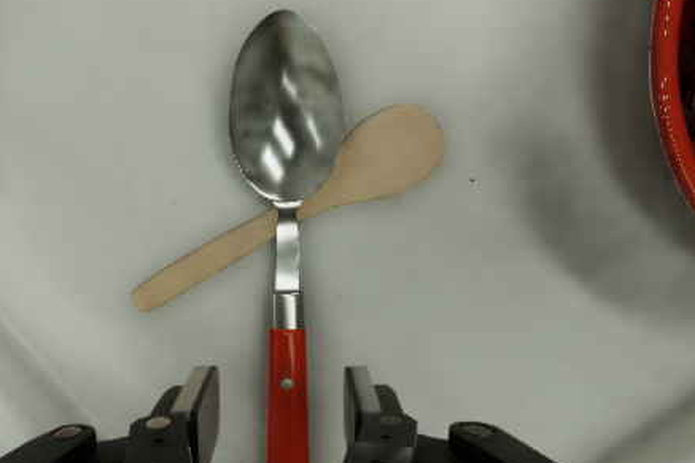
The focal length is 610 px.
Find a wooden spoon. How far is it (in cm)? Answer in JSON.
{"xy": [372, 145], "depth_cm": 21.7}
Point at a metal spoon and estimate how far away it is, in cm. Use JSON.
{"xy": [279, 118], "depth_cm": 21.4}
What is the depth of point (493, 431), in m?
0.132
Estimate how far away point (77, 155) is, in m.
0.221
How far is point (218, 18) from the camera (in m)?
0.212
